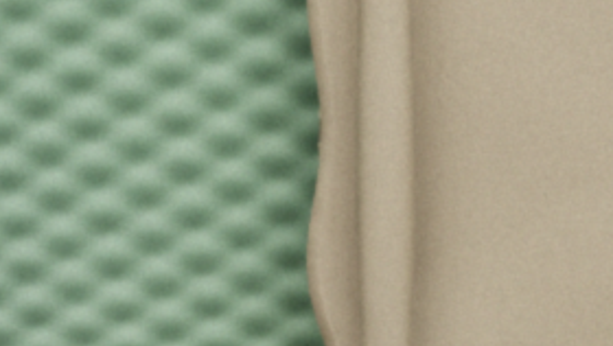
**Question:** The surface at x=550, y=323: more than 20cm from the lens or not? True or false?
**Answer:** False

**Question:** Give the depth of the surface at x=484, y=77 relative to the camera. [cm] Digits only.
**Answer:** 15.8

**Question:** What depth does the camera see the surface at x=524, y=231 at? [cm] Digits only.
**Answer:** 16.3

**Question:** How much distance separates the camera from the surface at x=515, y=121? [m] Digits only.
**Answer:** 0.159

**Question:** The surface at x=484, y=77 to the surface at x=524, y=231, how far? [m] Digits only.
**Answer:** 0.020

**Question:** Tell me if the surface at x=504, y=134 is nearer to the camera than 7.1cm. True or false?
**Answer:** False

